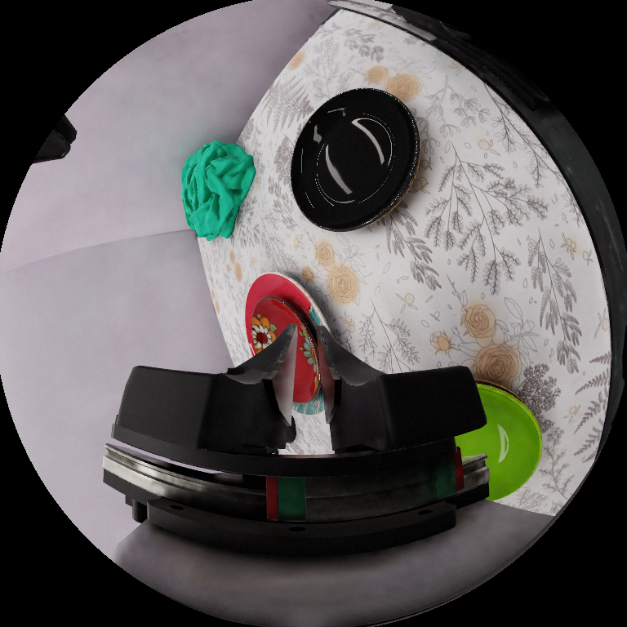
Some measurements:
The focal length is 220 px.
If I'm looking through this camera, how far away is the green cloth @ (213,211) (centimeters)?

34 centimeters

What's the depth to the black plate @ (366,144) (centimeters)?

15 centimeters

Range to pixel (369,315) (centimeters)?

22 centimeters

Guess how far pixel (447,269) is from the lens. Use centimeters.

15 centimeters

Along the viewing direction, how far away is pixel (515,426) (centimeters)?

10 centimeters

